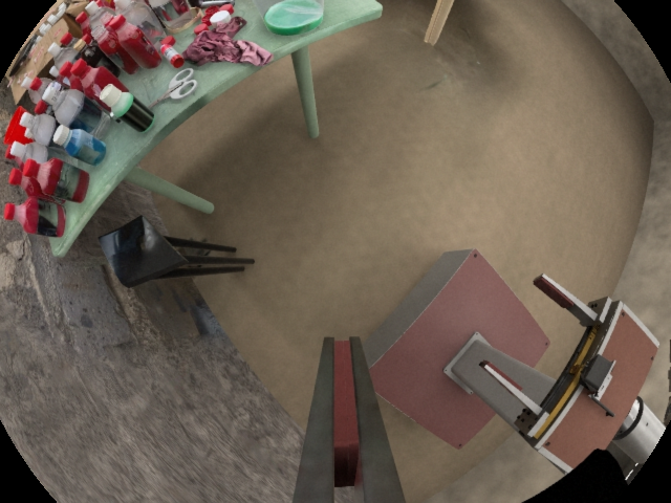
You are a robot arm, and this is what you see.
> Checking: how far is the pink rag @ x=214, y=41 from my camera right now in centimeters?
approximately 32 cm
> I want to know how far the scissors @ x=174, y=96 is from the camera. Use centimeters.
approximately 34 cm
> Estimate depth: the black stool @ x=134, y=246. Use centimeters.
approximately 43 cm
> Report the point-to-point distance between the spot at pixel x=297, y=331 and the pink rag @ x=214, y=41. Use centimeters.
approximately 104 cm
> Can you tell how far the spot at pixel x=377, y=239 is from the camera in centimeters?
approximately 108 cm
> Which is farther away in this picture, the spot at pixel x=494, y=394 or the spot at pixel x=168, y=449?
the spot at pixel x=494, y=394
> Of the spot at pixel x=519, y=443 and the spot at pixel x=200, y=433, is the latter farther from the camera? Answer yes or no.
no
